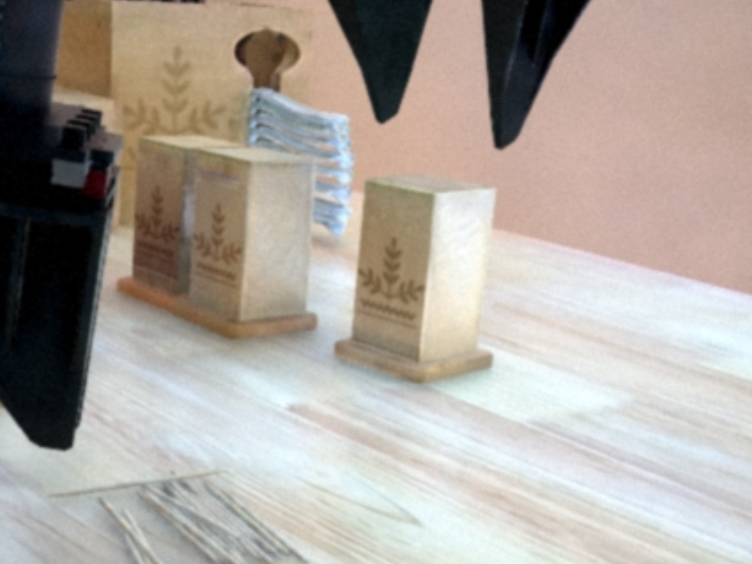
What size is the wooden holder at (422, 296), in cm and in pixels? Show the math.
Physical span ≈ 8.6 cm
Edges: (414, 362), (431, 175)
Apparent span = √((431 - 414)² + (362 - 175)²) = 188 px
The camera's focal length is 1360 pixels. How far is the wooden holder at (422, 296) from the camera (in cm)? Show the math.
Depth = focal length × physical span / apparent span = 1360 × 8.6 / 188 = 62.2 cm
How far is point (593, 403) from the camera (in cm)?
59.6
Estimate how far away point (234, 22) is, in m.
0.921
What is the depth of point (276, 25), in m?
0.944
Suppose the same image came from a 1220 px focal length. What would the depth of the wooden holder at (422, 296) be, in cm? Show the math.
Depth = focal length × physical span / apparent span = 1220 × 8.6 / 188 = 55.8 cm
